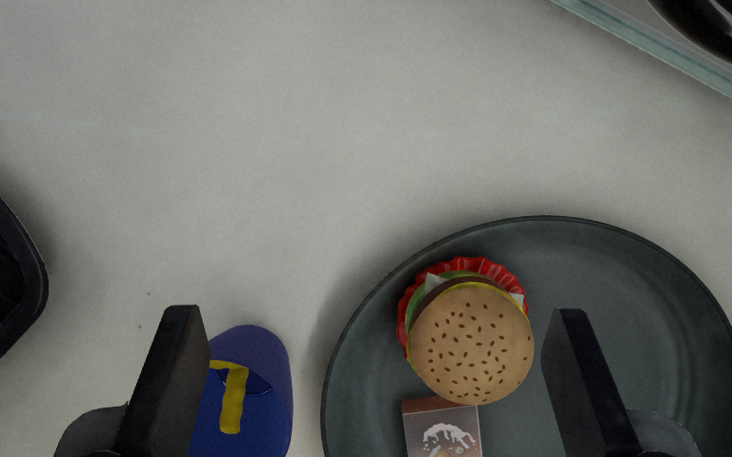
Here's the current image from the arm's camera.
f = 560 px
Question: Need the left-right offset of the toy hamburger wrt the fingertips.
[A] right: 43 millimeters [B] left: 43 millimeters
Answer: A

Question: Find: distance between gripper tips and the toy fry located at (239, 377).
[A] 222 millimeters [B] 405 millimeters
Answer: A

Question: how far away is pixel (192, 11) from the camera in this shot
[A] 2722 millimeters [B] 324 millimeters [C] 659 millimeters [D] 1339 millimeters
Answer: B

Question: Do we move right or left to line up with pixel (69, 318)?
[A] left [B] right
Answer: A

Question: How far off is pixel (75, 318) from the hand's fingertips?
[A] 290 millimeters [B] 593 millimeters [C] 415 millimeters
Answer: A

